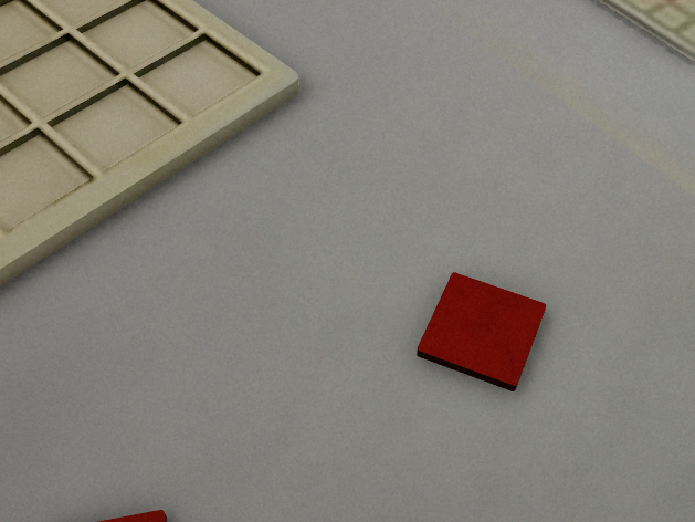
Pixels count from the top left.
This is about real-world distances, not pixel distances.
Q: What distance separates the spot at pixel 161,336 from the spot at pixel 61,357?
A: 2.3 centimeters
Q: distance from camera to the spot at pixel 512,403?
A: 19.1 centimeters
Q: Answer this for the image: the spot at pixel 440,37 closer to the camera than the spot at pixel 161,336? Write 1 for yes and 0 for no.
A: 0
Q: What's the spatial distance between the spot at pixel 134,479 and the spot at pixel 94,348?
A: 3.5 centimeters
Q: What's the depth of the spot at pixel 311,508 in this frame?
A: 17.8 centimeters
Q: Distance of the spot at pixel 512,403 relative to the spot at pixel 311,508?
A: 5.1 centimeters
